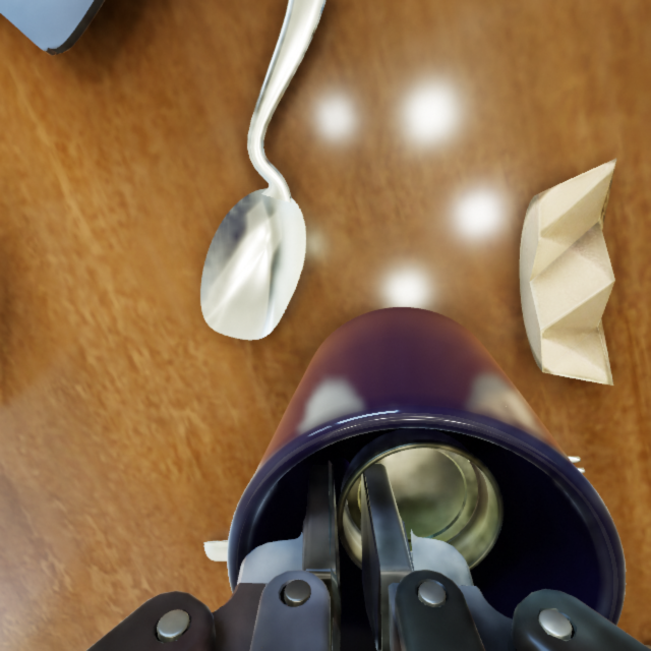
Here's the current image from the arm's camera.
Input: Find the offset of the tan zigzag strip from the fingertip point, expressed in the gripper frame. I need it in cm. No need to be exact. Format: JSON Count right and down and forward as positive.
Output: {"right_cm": 8, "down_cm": -6, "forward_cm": 4}
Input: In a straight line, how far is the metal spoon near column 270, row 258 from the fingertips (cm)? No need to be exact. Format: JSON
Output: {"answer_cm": 10}
